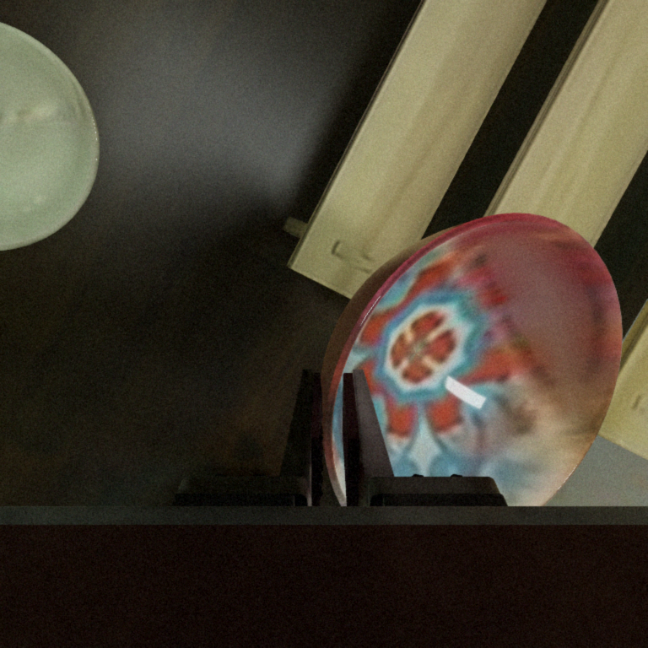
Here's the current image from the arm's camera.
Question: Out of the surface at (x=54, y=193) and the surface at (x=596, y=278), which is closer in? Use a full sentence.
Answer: Checking the surface at (x=54, y=193) against the surface at (x=596, y=278), the one with less depth is the surface at (x=596, y=278).

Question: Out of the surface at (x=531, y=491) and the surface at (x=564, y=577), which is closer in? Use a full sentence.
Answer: Checking the surface at (x=531, y=491) against the surface at (x=564, y=577), the one with less depth is the surface at (x=564, y=577).

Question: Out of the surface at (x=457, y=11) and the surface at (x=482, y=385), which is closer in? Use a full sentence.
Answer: Checking the surface at (x=457, y=11) against the surface at (x=482, y=385), the one with less depth is the surface at (x=482, y=385).

